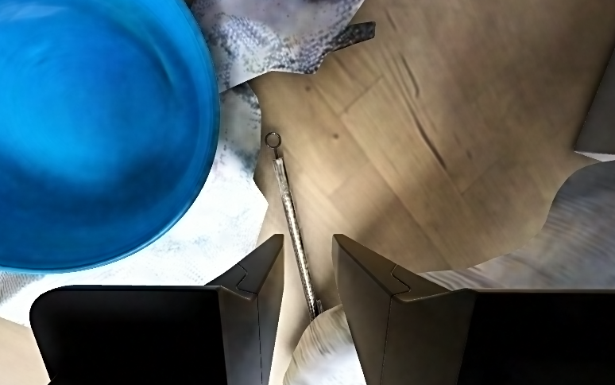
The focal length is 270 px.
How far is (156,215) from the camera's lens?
10.4cm

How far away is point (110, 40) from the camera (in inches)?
4.12

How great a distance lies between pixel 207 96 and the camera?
0.305 feet

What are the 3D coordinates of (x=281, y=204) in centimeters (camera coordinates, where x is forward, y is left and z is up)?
(15.0, 1.6, -0.7)

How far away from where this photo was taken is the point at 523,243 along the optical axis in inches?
8.26

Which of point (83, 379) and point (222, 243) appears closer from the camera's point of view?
point (83, 379)

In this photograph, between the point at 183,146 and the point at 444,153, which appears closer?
the point at 183,146

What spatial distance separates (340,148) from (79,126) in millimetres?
127

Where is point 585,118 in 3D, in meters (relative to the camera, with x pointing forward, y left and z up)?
(0.200, -0.181, 0.049)

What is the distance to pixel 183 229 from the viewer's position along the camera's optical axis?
0.131 metres

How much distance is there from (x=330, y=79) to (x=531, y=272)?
0.116 meters

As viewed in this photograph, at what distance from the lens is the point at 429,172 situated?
17.4 cm

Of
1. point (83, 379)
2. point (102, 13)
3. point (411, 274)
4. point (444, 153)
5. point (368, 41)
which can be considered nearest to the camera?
point (83, 379)

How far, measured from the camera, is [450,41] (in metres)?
0.159

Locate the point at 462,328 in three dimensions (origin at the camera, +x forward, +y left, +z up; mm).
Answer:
(41, -21, -19)

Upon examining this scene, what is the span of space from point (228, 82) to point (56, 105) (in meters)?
0.075

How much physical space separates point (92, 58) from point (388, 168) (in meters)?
0.157

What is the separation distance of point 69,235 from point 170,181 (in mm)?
45

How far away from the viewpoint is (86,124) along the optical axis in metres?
0.108

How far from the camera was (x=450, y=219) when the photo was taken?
7.35 inches

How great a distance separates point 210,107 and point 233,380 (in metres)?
0.081

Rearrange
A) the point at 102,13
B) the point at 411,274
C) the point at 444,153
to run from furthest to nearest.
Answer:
the point at 444,153, the point at 102,13, the point at 411,274

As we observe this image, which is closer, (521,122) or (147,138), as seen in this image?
(147,138)
